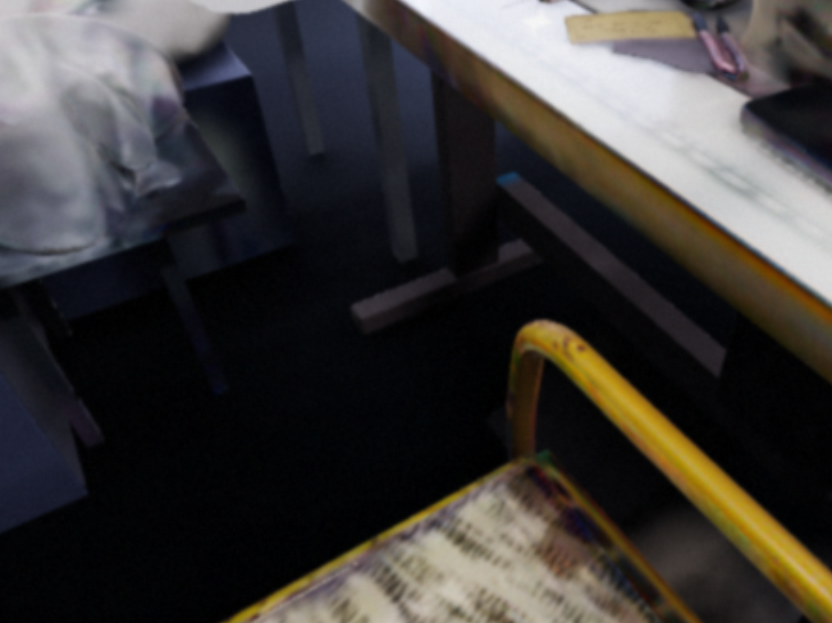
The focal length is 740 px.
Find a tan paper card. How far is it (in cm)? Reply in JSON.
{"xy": [610, 27], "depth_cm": 52.7}
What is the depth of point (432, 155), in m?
1.823
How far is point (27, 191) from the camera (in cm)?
84.5
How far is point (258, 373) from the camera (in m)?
1.293
